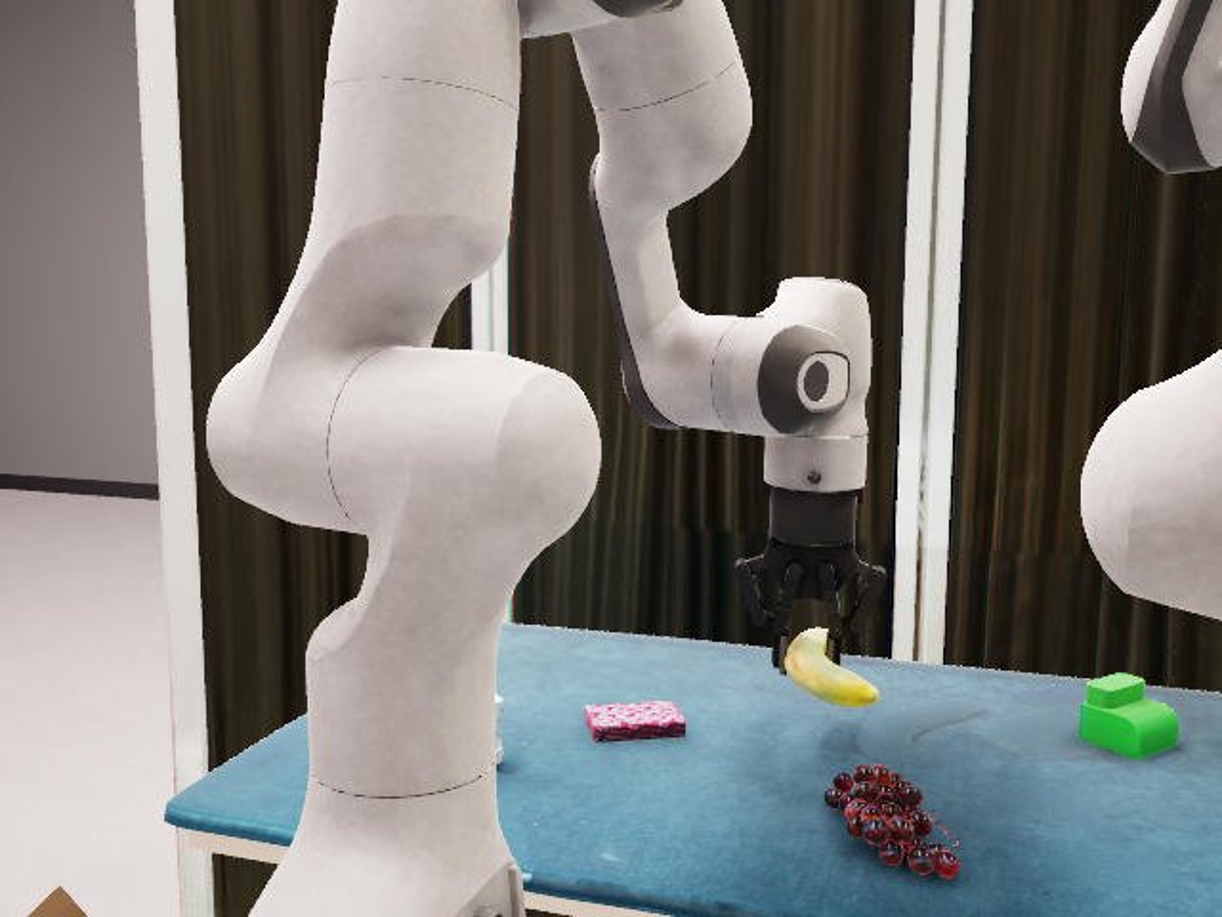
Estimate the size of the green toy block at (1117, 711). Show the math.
Physical size ≈ 8.5 cm
Endpoints: (1085, 701), (1177, 731)
Apparent size = √((1177 - 1085)² + (731 - 701)²) = 97 px
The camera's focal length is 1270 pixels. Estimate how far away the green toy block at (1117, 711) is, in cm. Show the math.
Distance = focal length · physical size / apparent size = 1270 · 8.5 / 97 = 111.3 cm
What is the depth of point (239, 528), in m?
1.85
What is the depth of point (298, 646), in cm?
187.0
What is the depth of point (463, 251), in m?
0.70
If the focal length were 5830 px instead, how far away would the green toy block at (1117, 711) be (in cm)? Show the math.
Distance = focal length · physical size / apparent size = 5830 · 8.5 / 97 = 510.9 cm
